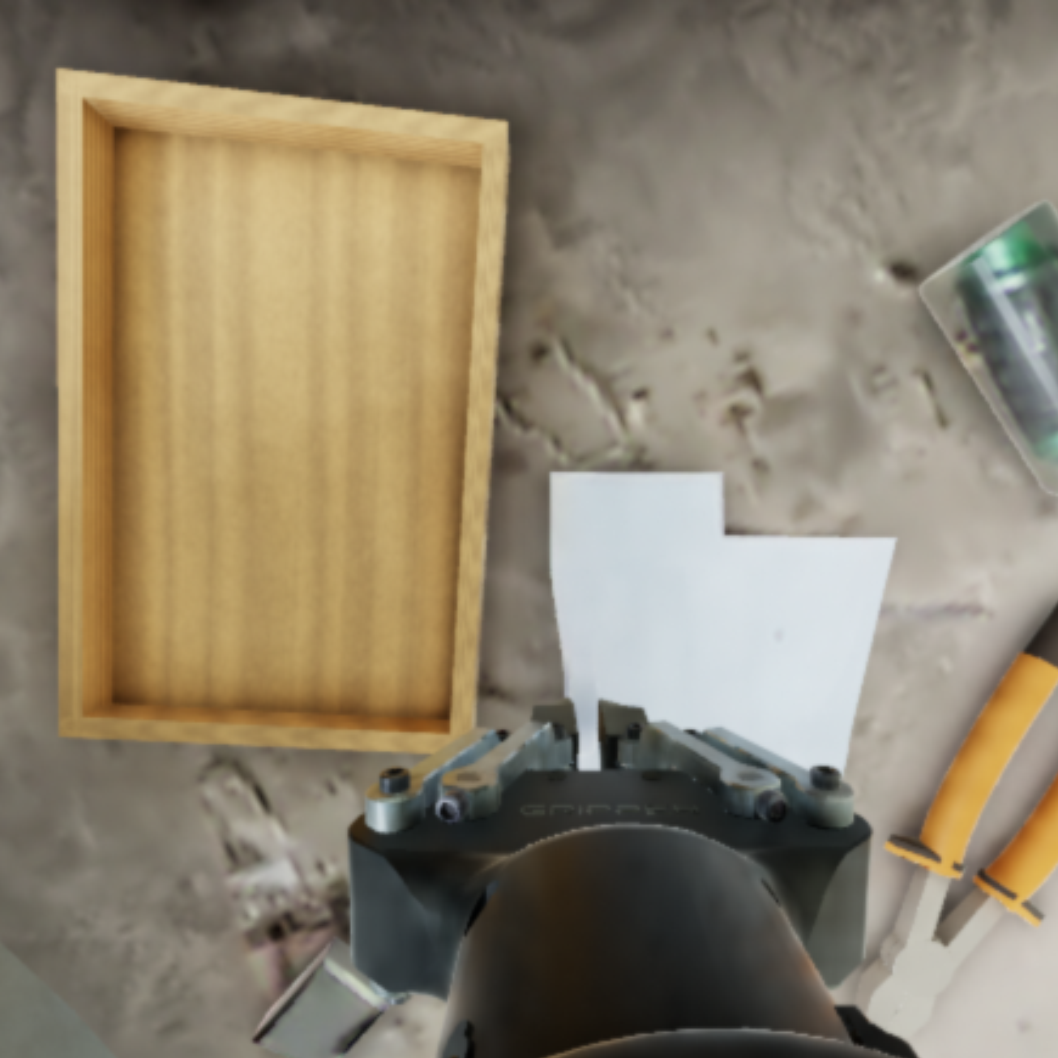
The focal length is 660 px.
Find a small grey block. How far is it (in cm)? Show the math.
Location: (331, 1005)
Opposite edges: (292, 985), (355, 1043)
Size in the image = sqrt((355 - 292)**2 + (1043 - 985)**2) = 86 px
True size ~ 3.5 cm
Distance from the camera = focal length * true size / size in the image = 660 * 3.5 / 86 = 26.9 cm
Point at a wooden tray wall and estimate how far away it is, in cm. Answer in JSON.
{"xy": [266, 108], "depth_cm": 22.6}
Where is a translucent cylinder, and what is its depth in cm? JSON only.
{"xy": [1022, 358], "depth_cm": 24.5}
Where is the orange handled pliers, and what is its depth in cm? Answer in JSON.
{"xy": [1032, 677], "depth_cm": 27.0}
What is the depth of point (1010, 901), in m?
0.277
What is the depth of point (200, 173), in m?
0.242
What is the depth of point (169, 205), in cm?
24.3
